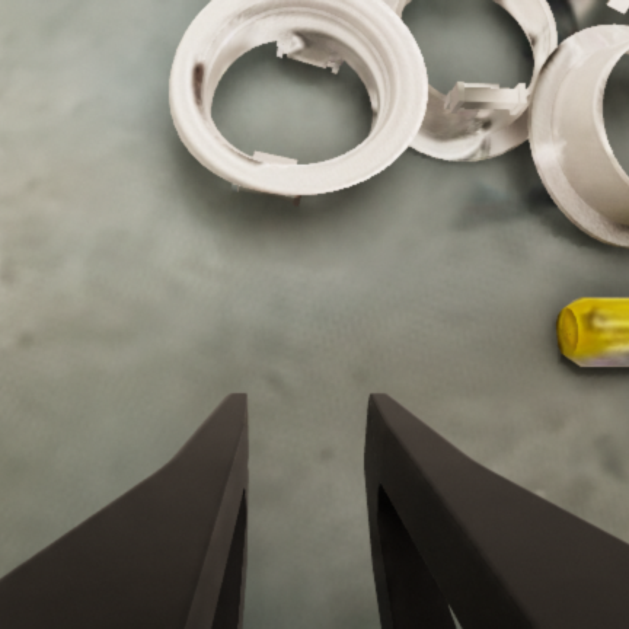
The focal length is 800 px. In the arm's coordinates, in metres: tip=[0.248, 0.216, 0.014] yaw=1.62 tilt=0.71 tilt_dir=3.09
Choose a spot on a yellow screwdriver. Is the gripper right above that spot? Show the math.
Yellow screwdriver: at (587, 339)
Going straight down, the gripper lands at: (261, 444)
Offset right in the picture ≈ 0.084 m
Offset up in the picture ≈ 0.027 m
Picture right, in the arm's axes = (cos(yaw), sin(yaw)) = (cos(1.62), sin(1.62)) = (-0.049, 0.999)
Picture up, in the arm's axes = (-sin(yaw), cos(yaw)) = (-0.999, -0.049)
Move = offset right × picture right + offset up × picture up = 0.084 × (-0.049, 0.999) + 0.027 × (-0.999, -0.049) = (-0.031, 0.083) m
New position = tip + move = (0.248, 0.216) + (-0.031, 0.083) = (0.217, 0.299) m
Distance to move = √((-0.031)² + 0.083²) = 0.089 m
Lined up (within 0.02 m)? 0.089 ≥ 0.02, so no
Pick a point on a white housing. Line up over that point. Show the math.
White housing: at (568, 109)
Going straight down, the gripper lands at: (261, 444)
Offset right in the picture ≈ 0.078 m
Offset up in the picture ≈ 0.086 m
Picture right, in the arm's axes = (cos(yaw), sin(yaw)) = (cos(1.62), sin(1.62)) = (-0.049, 0.999)
Picture up, in the arm's axes = (-sin(yaw), cos(yaw)) = (-0.999, -0.049)
Move = offset right × picture right + offset up × picture up = 0.078 × (-0.049, 0.999) + 0.086 × (-0.999, -0.049) = (-0.090, 0.074) m
New position = tip + move = (0.248, 0.216) + (-0.090, 0.074) = (0.158, 0.290) m
Distance to move = √((-0.090)² + 0.074²) = 0.117 m
Already lined up (within 0.02 m)? 0.117 ≥ 0.02, so no
